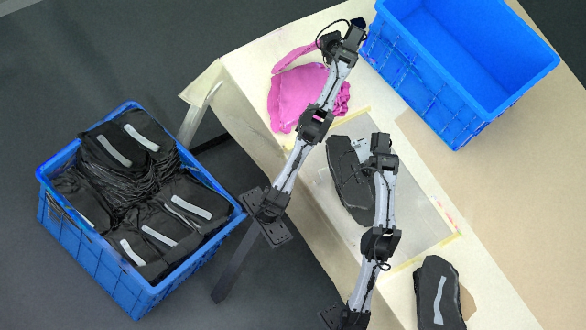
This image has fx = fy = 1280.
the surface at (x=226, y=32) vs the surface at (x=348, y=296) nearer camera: the surface at (x=348, y=296)
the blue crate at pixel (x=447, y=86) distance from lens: 4.31 meters
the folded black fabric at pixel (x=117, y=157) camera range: 4.55 meters
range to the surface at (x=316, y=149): 4.36 meters
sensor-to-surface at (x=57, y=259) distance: 4.73 meters
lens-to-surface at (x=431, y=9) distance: 4.72 meters
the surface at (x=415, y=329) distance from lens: 4.16 meters
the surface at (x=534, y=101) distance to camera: 4.70 meters
